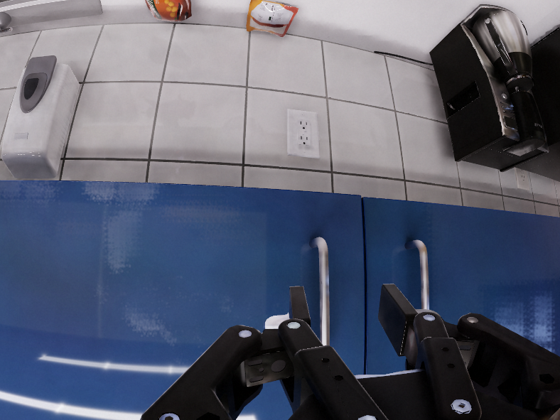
1. the point at [3, 378] relative to the jaws, all three axes please
Give it in centimetres. Use a full sentence.
The move that takes the tool tip to the point at [3, 378], in its own frame, is 29cm to the left, 11cm down and 2cm forward.
2. Are my fingertips within 8.5cm of the point at [305, 267]?
No
